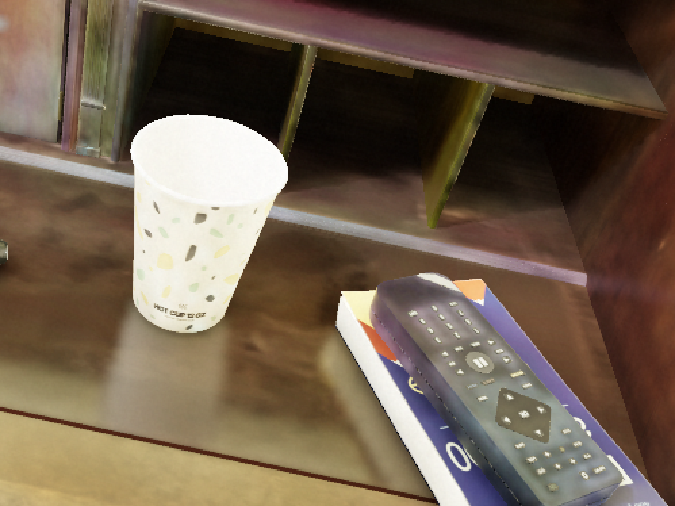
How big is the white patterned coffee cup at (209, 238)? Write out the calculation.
Physical size ≈ 12.9 cm
Edges: (209, 116), (209, 328)
Size in the image = 328 - 116 = 212 px
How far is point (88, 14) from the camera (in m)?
0.577
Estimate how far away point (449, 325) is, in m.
0.488
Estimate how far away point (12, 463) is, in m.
0.438
